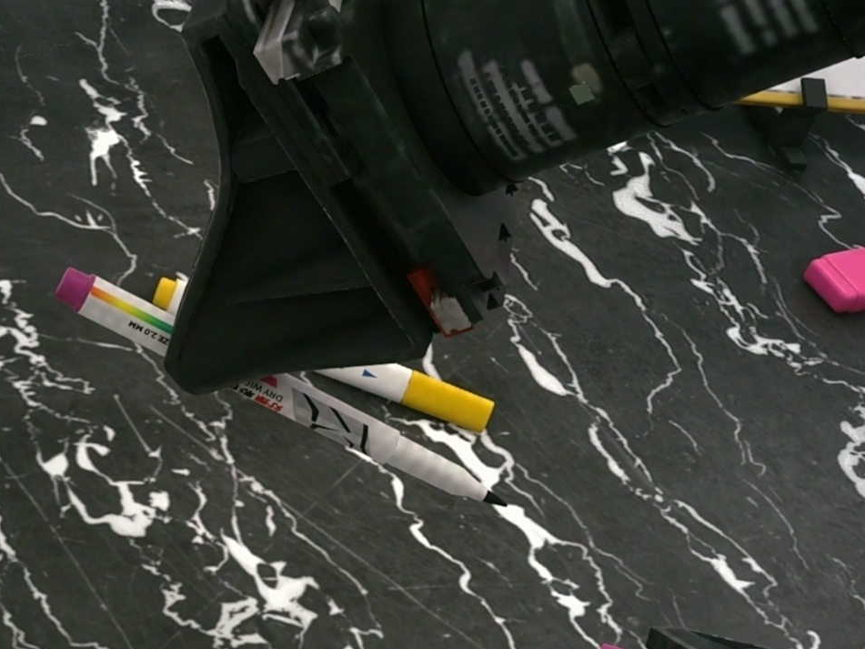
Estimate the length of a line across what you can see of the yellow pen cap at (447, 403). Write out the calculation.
Physical span ≈ 3.0 cm
Edges: (407, 387), (488, 419)
Apparent span = √((488 − 407)² + (419 − 387)²) = 87 px
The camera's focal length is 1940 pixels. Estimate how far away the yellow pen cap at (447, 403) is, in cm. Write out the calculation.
Distance from the camera = focal length × physical span ÷ apparent span = 1940 × 3.0 ÷ 87 = 66.9 cm
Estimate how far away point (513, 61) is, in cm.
41.9
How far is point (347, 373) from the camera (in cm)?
67.1
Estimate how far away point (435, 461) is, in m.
0.53
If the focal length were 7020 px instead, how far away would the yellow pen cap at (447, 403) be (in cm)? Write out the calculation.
Distance from the camera = focal length × physical span ÷ apparent span = 7020 × 3.0 ÷ 87 = 242.1 cm
